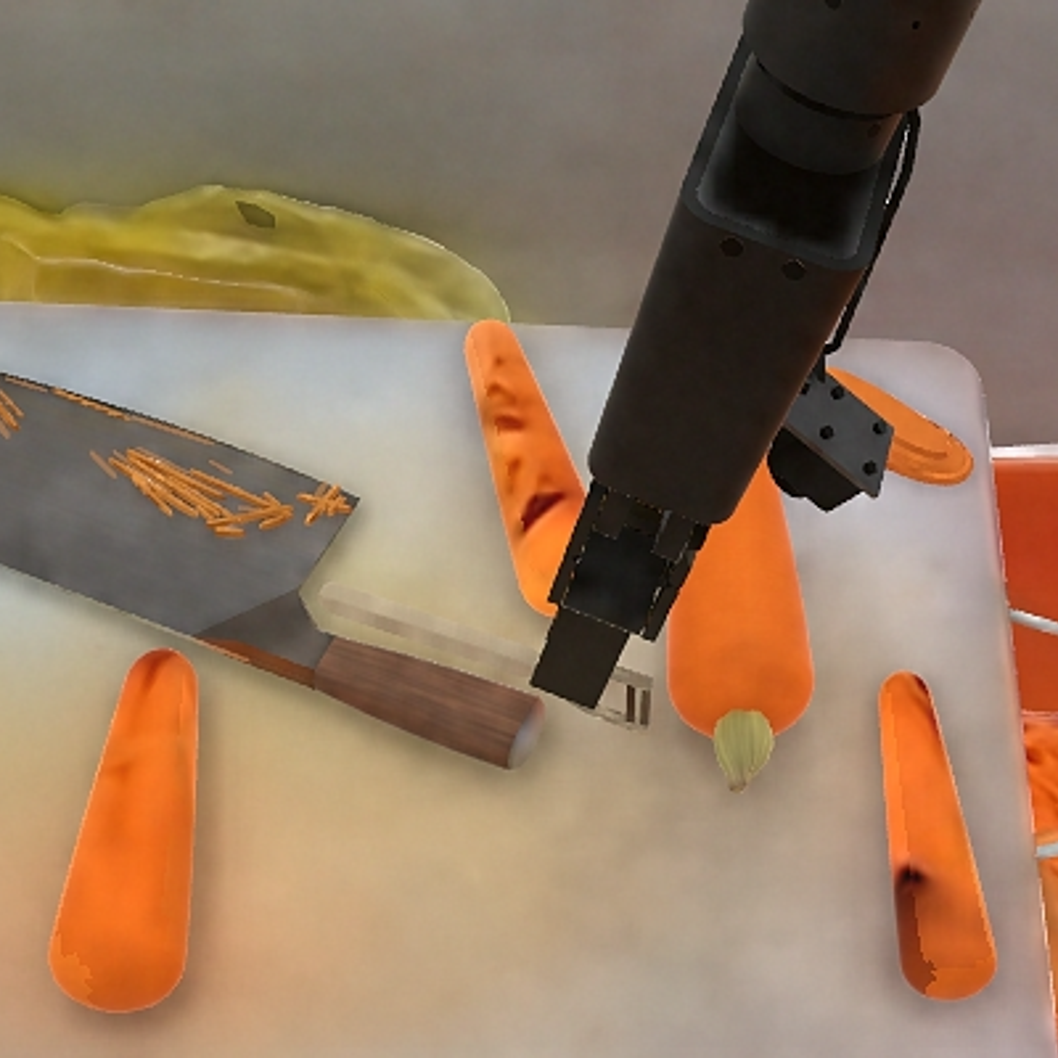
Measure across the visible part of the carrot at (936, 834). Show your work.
Actual span ~ 2.7 cm
Endpoints: (888, 840), (967, 831)
Span in pixels = sqrt((967 - 888)**2 + (840 - 831)**2) = 80 px
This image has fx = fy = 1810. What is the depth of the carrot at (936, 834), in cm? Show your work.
Distance = focal length * actual span / span in pixels = 1810 * 2.7 / 80 = 61.1 cm
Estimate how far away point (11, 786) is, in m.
0.674
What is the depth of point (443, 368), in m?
0.787
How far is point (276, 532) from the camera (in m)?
0.728
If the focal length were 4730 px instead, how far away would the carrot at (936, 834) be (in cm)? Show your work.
Distance = focal length * actual span / span in pixels = 4730 * 2.7 / 80 = 159.6 cm
